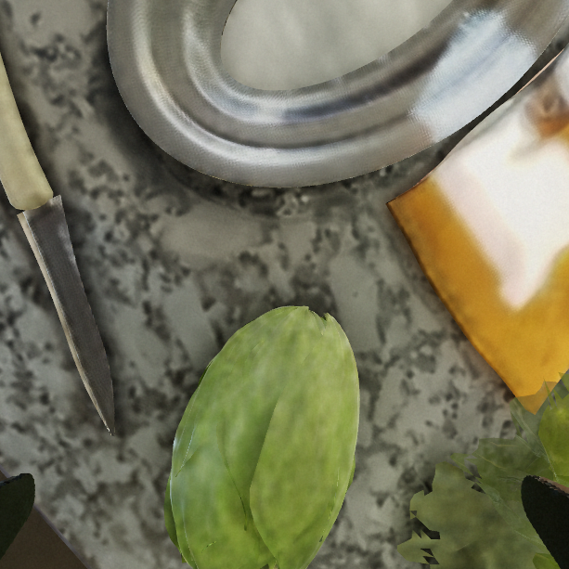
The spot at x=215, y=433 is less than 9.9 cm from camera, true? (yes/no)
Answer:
no
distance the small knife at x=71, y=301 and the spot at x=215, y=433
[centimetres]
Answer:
Approximately 8.3 cm.
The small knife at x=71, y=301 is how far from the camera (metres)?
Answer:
Approximately 0.183 m.
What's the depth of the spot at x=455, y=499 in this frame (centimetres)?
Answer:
Approximately 20.7 cm.
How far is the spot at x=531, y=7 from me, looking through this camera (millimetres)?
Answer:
193 mm from the camera.
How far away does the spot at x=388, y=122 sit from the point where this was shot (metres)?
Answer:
0.190 m or so.
